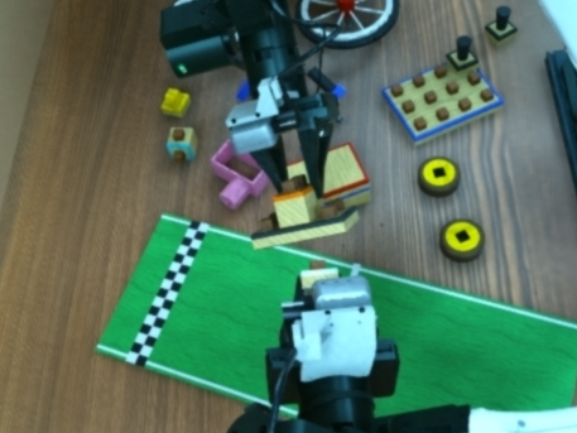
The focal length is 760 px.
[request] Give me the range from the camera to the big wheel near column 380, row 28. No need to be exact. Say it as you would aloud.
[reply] One hundred six centimetres
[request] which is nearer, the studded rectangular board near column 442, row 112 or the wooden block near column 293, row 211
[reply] The wooden block
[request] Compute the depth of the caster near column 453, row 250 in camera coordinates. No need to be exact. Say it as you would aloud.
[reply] Eighty-nine centimetres
